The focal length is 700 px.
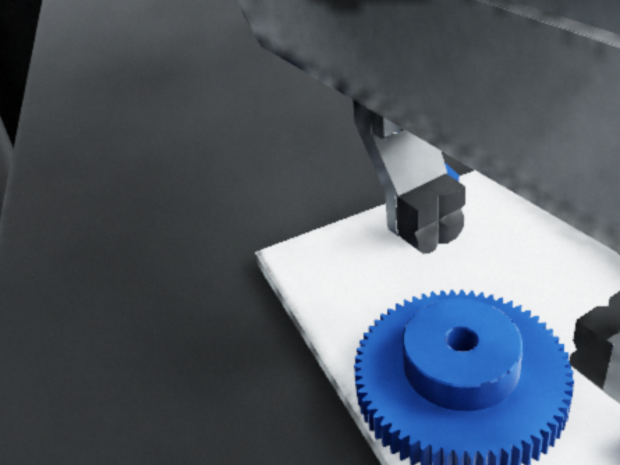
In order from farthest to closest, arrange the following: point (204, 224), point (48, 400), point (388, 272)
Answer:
point (204, 224)
point (388, 272)
point (48, 400)

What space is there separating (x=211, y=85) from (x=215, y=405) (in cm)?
22.9

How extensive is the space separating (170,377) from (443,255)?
0.348 feet

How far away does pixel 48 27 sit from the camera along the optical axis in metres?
0.510

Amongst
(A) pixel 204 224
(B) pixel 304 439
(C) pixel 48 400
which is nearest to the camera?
(B) pixel 304 439

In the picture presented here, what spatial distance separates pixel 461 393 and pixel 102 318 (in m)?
0.139

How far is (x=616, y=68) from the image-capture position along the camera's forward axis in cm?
10.7

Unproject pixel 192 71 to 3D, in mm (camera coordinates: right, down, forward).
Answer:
(-71, -97, 423)

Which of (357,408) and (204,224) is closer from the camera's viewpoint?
(357,408)

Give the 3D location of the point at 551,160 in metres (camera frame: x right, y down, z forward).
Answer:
(0.044, -0.013, 0.127)

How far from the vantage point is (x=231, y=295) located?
0.265 metres

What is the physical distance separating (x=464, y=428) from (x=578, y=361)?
0.043m

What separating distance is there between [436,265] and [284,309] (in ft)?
0.188

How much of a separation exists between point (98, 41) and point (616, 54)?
1.415 ft

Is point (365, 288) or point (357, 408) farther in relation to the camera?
point (365, 288)

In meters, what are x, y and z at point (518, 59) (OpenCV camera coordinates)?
(0.037, -0.031, 0.124)

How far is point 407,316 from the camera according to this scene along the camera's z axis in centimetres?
22.4

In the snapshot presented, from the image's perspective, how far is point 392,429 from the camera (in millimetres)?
193

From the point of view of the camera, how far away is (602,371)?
0.504ft

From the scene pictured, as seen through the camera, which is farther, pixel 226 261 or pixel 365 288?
pixel 226 261

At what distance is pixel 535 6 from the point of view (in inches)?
4.68

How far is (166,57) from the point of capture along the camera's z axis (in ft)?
1.456

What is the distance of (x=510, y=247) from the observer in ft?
0.850
